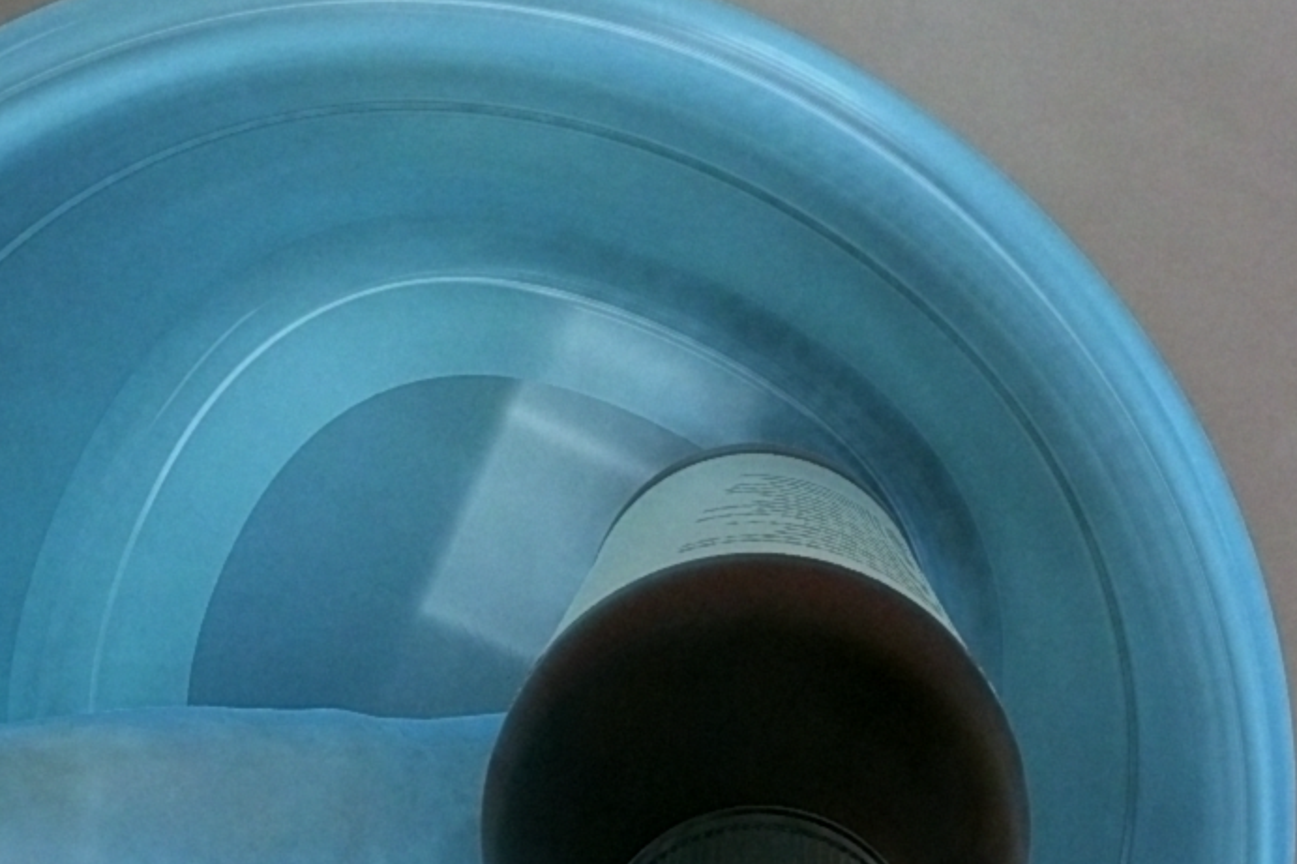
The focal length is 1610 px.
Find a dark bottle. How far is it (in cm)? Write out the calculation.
Location: (793, 649)
Edge pixels: (493, 751), (1017, 742)
Apparent span = sqrt((1017 - 493)^2 + (751 - 742)^2) = 524 px
Actual span: about 5.9 cm
Depth = focal length * actual span / apparent span = 1610 * 5.9 / 524 = 18.1 cm
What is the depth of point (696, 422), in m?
0.319
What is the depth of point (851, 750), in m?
0.163
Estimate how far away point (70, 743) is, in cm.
21.1
